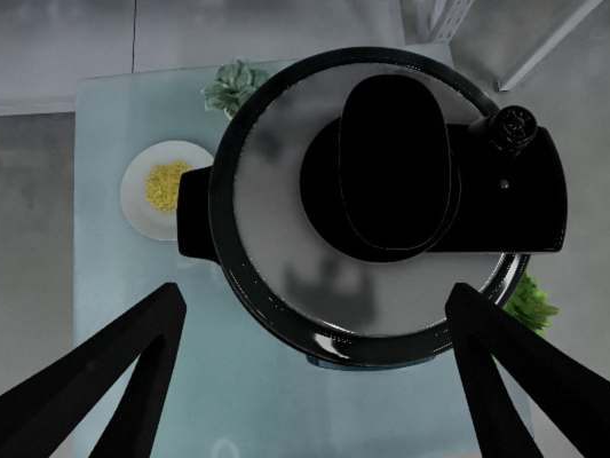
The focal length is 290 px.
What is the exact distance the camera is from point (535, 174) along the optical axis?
182mm

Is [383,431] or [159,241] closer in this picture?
[383,431]

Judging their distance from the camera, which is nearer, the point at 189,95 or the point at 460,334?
the point at 460,334

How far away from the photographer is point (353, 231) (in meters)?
0.174

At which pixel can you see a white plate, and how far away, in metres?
[179, 151], 0.448 metres

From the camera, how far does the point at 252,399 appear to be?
39.8 cm

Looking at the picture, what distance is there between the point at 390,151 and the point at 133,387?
14.0 cm

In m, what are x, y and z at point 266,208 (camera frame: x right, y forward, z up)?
(-0.026, 0.195, 0.014)

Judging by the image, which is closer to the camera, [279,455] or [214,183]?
[214,183]

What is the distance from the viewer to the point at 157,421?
0.275ft

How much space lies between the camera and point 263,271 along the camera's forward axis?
0.191m

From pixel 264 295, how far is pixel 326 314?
0.138 ft

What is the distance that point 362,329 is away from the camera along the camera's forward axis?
18.3 centimetres

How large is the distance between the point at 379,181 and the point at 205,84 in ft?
1.453

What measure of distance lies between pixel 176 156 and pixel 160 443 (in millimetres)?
403

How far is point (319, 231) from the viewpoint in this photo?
7.00 inches

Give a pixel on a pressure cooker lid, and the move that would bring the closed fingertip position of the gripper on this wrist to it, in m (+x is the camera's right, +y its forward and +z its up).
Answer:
(316, 234), offset (0.004, 0.093, 0.018)

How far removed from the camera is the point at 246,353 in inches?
16.05

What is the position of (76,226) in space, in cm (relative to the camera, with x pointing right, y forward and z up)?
(-34.3, 44.5, 0.4)
